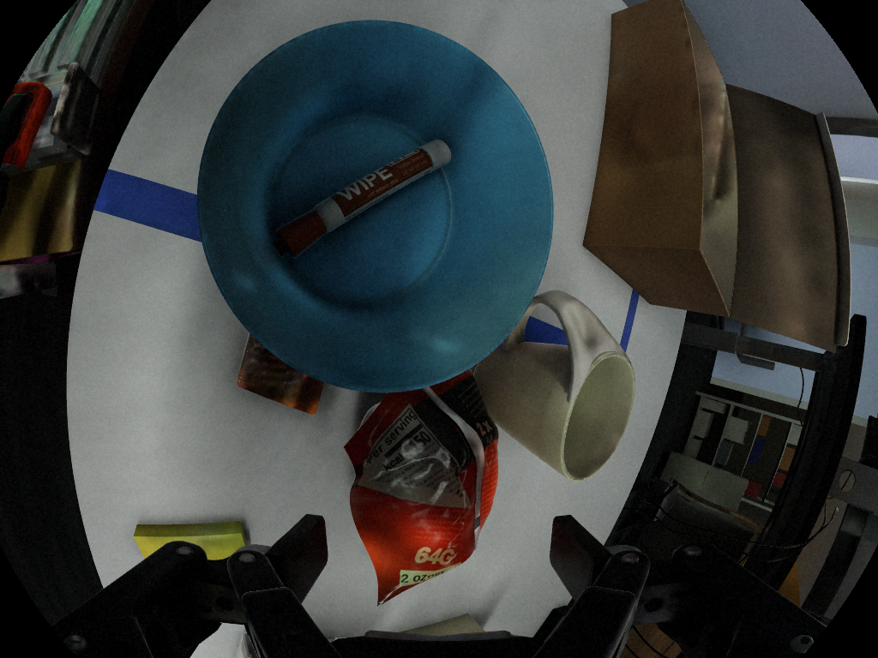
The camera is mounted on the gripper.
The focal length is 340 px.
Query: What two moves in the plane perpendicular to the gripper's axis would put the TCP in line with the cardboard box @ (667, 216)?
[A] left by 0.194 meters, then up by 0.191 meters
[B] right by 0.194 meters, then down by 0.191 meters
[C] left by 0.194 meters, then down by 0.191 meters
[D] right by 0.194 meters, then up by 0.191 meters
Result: [D] right by 0.194 meters, then up by 0.191 meters
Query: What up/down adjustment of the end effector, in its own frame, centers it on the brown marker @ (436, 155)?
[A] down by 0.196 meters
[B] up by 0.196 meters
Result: [B] up by 0.196 meters
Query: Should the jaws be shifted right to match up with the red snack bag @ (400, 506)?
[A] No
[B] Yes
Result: [A] No
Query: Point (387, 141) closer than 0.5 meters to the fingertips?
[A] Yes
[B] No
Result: [A] Yes
